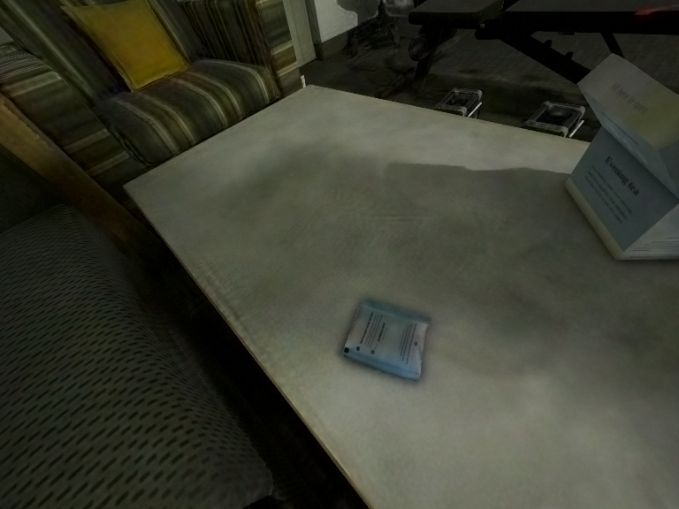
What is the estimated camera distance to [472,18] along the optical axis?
107.8 centimetres

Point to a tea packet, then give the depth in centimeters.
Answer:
[375, 330], 26.3 centimeters

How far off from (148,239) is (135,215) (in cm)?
16.6

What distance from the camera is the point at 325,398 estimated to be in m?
0.24

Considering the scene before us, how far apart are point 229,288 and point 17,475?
0.809 feet

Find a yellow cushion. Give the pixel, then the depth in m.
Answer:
[127,41], 0.936 m

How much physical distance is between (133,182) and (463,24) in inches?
55.36

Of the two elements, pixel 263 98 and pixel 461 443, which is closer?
pixel 461 443

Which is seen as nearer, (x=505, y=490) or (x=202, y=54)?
(x=505, y=490)

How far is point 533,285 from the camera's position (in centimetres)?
27.2

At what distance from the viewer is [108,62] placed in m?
0.99

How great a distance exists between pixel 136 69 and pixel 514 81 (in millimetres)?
1880

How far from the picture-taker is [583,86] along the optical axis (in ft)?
0.82

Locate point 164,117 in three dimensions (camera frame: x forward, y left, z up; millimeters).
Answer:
(829, 567, 441)

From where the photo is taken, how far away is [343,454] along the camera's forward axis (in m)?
0.21

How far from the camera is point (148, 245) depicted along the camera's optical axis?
101.6cm

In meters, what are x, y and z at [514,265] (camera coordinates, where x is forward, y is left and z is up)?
(0.290, -0.198, -0.012)

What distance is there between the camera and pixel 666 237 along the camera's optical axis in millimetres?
243
